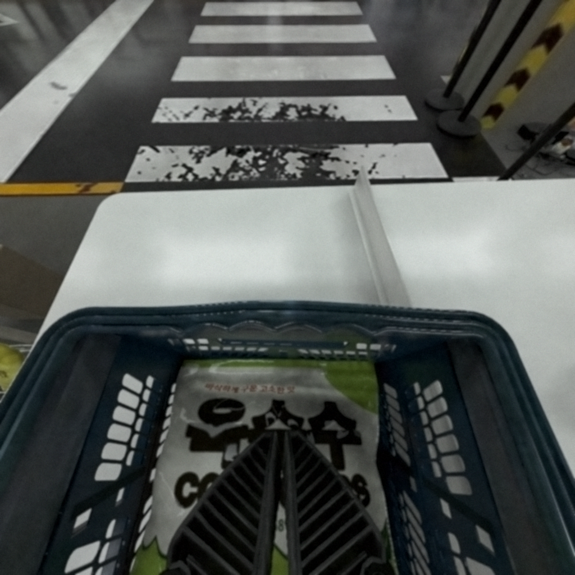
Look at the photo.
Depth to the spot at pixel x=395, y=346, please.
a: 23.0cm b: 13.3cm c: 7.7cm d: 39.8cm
b
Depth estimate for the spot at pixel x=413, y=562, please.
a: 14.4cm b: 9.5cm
a
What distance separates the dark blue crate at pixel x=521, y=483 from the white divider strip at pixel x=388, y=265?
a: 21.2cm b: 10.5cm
a
